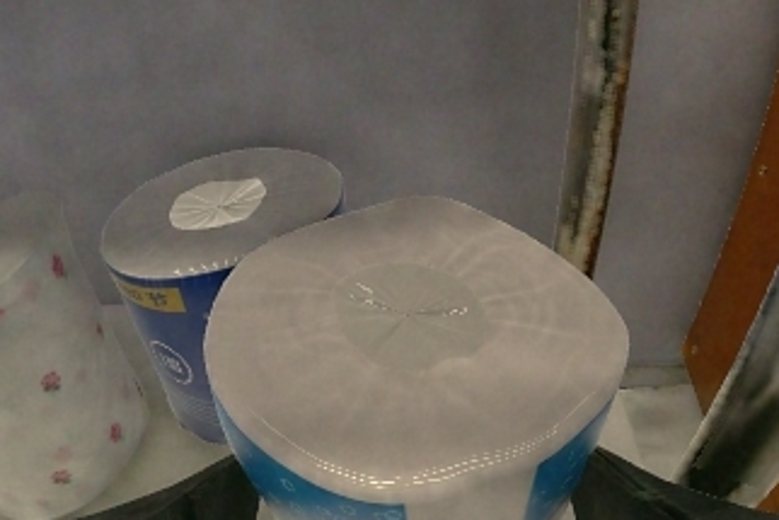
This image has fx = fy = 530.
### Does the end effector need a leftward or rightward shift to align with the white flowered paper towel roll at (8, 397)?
Left

